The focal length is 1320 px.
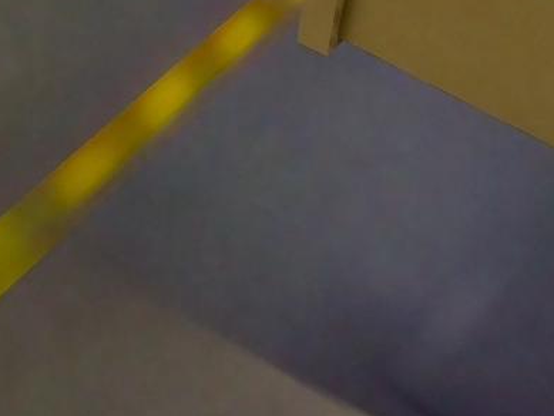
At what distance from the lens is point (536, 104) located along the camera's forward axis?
2.254 ft

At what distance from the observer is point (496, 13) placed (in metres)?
0.67

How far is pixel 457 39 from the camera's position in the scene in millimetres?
690

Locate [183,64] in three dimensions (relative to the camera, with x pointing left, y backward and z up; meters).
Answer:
(0.115, -1.632, 0.176)

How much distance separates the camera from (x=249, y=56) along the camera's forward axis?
5.434ft

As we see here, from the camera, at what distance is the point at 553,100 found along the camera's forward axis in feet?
2.23

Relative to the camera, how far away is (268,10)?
1.72 metres

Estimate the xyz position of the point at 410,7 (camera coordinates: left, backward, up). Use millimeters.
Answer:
(-71, -695, 105)

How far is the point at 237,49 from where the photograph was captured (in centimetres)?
166.2

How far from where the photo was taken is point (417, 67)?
2.355 feet

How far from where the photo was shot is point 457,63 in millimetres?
700

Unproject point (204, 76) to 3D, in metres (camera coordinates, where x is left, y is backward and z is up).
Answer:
(0.088, -1.622, 0.161)
